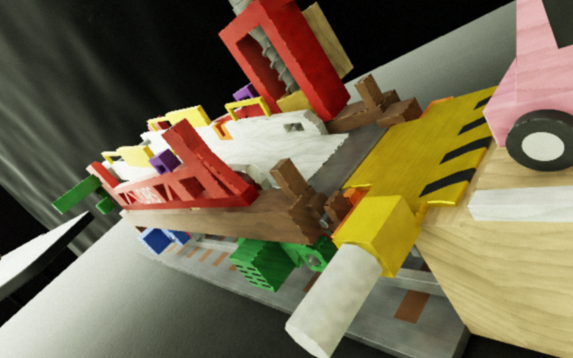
For the log: distance between the truss located at (161, 186) and the underframe located at (306, 200)? Reply in plain English.
Around 5.5 inches.

Tell me the distance between the camera and pixel (334, 43). Reply in plain English.
It's roughly 8.8 inches from the lens.

I'd like to know which is nearer the camera: the underframe located at (306, 200) or pixel (159, 328). Reply in plain English.
Pretty sure it's the underframe located at (306, 200).

Is the truss located at (161, 186) or pixel (422, 221) the nearer one? Reply in plain English.
Pixel (422, 221), I think.

ok so pixel (490, 328) and pixel (371, 305), which one is further away from the camera in this shot
Reply in plain English.
It would be pixel (371, 305).

